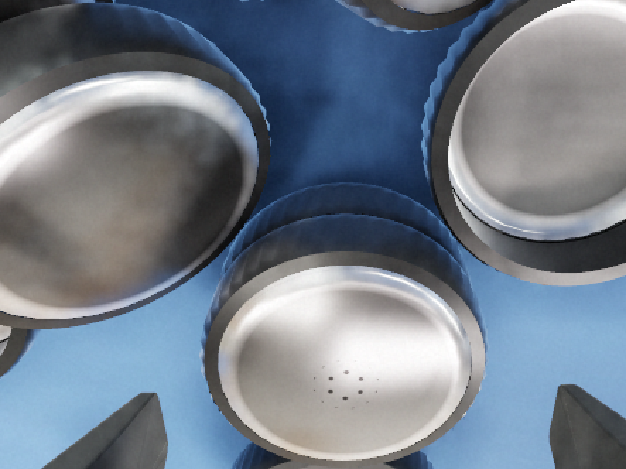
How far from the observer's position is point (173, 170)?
91 millimetres

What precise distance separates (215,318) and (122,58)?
0.050m

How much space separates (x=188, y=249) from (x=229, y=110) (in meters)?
0.028

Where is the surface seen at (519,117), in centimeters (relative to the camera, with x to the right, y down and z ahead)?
(4.0, -2.3, 10.8)

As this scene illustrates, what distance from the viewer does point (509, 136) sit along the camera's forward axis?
4.33 inches

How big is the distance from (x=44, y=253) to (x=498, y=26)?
76 mm

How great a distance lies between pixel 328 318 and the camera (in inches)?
4.06

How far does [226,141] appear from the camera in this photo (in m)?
0.095

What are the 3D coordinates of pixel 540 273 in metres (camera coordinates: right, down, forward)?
(0.043, 0.007, 0.106)

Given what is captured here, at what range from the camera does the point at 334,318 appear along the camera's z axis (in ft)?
0.338

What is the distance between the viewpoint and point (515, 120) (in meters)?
0.108

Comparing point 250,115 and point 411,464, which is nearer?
point 250,115

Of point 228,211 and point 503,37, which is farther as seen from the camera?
point 228,211

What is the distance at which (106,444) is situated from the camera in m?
0.086

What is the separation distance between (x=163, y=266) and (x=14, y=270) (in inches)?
0.96

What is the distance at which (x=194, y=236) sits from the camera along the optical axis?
10.5 cm

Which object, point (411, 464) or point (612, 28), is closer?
point (612, 28)
